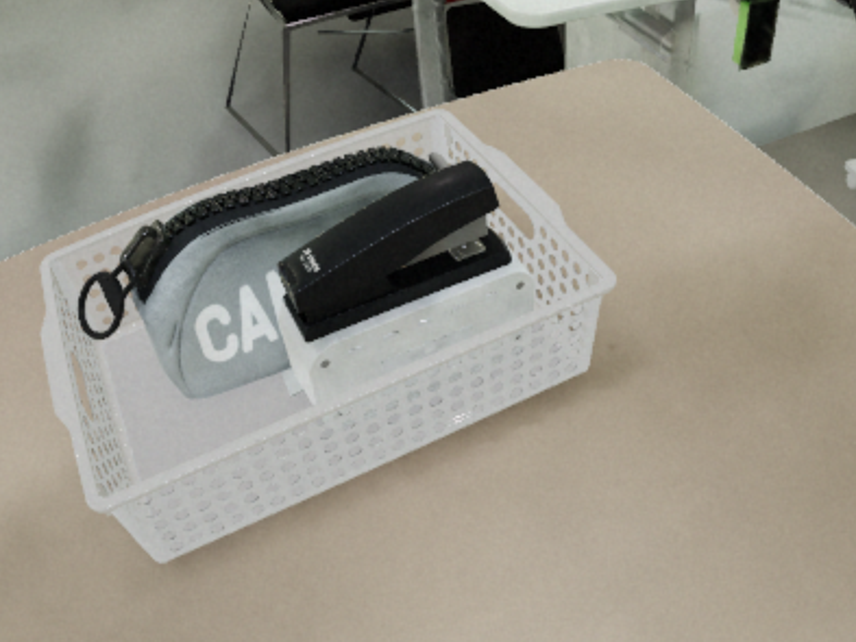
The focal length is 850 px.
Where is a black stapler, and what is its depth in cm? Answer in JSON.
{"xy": [353, 275], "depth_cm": 40.2}
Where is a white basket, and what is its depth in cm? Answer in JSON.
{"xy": [249, 473], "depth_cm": 39.1}
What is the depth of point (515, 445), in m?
0.464
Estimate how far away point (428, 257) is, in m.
0.433
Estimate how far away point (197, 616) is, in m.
0.386
